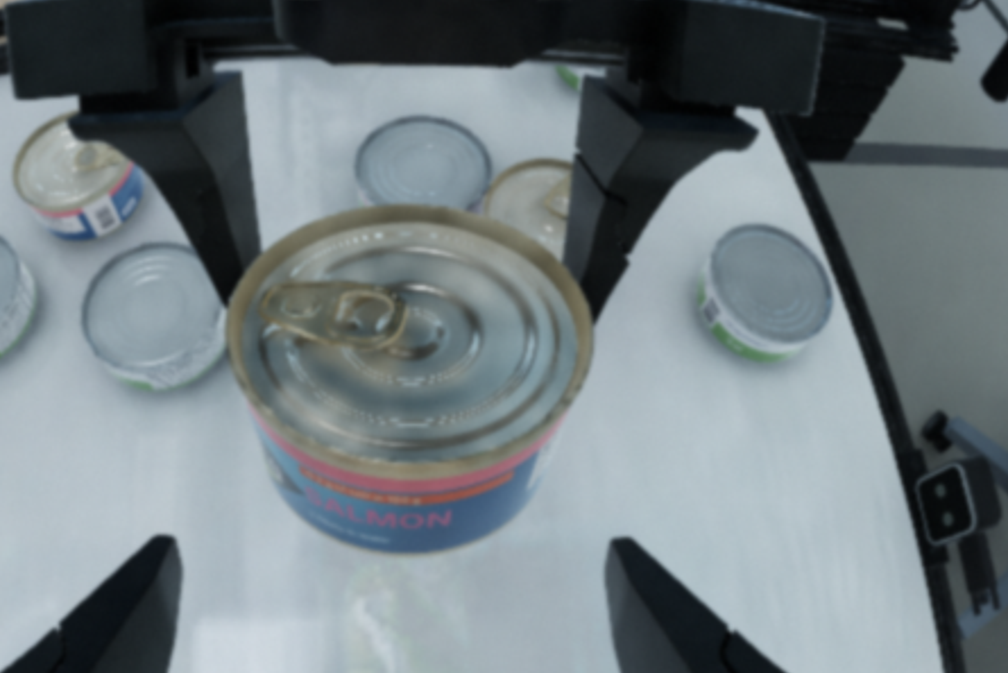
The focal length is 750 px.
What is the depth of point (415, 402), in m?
0.161
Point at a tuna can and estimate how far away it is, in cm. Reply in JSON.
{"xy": [748, 304], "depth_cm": 42.0}
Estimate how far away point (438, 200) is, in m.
0.451
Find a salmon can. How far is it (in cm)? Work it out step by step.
Position in the image: (377, 409)
Endpoints: (228, 301), (558, 441)
Apparent size = √((558 − 228)² + (441 − 301)²) = 358 px
Actual size ≈ 8.3 cm
Depth = focal length × actual size ÷ apparent size = 750 × 8.3 ÷ 358 = 17.4 cm
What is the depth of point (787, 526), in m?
0.385
